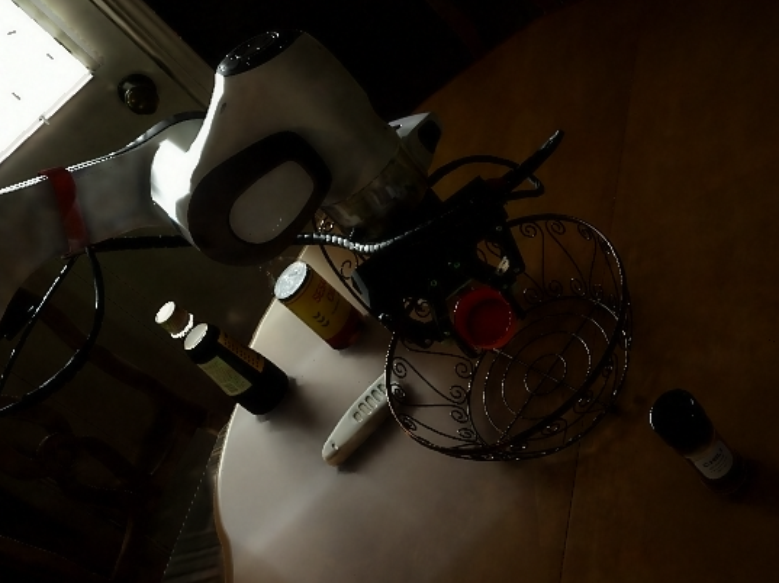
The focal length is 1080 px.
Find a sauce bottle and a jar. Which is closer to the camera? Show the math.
Sauce bottle: at (316, 299), depth ≈ 143.3 cm
Jar: at (724, 476), depth ≈ 100.8 cm
Compare the depths: 100.8 < 143.3
Closer: jar
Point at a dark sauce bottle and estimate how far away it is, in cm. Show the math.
Pixel: (266, 389)
Edge pixels: (215, 381), (245, 345)
Size in pixels = √((245 − 215)² + (381 − 345)²) = 47 px
True size ≈ 6.0 cm
Depth = focal length × true size ÷ size in pixels = 1080 × 6.0 ÷ 47 = 137.9 cm
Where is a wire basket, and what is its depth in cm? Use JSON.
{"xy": [472, 451], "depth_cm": 108.3}
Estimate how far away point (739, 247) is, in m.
1.22
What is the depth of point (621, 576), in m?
1.04
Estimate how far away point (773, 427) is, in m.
1.05
